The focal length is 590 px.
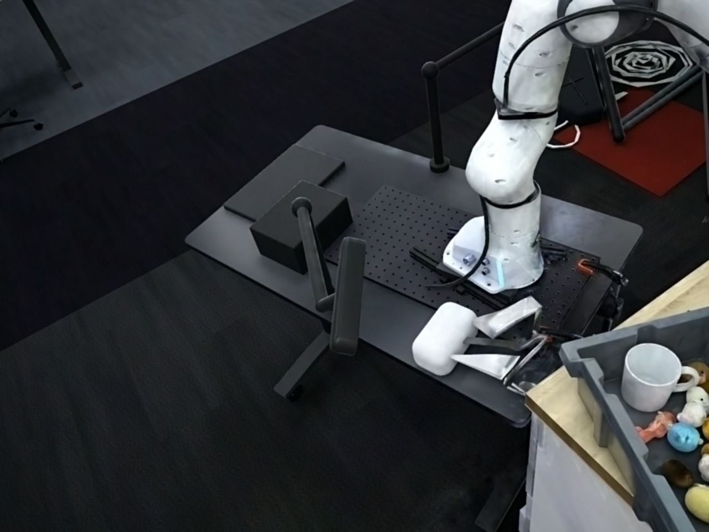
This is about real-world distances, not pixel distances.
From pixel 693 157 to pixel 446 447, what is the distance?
176.1 cm

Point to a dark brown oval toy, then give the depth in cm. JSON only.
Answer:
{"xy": [678, 473], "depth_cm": 86.2}

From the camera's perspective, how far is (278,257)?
1512 millimetres

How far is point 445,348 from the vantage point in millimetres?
1177

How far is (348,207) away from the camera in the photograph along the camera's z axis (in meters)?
1.538

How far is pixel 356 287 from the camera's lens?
2.648 ft

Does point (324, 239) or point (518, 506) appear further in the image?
point (518, 506)

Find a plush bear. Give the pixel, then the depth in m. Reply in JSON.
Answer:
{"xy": [690, 415], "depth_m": 0.893}

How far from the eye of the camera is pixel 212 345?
239.8cm

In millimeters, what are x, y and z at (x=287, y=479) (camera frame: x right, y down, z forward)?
(-220, 702, 1948)

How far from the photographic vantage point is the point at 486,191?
103.7 centimetres

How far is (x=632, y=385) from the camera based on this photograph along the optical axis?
93.1 centimetres

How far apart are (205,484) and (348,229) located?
3.444 ft

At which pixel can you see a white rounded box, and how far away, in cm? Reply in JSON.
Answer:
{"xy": [451, 323], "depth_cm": 121.2}

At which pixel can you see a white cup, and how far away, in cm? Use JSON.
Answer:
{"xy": [641, 381], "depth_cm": 90.6}

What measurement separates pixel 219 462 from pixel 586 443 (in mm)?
1418

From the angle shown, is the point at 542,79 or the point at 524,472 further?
the point at 524,472

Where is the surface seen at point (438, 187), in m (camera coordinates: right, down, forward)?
(0.230, -0.215, 1.627)

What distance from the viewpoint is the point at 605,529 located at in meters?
1.107

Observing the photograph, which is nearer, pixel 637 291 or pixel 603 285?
pixel 603 285

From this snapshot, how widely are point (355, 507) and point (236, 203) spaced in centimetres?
100.5
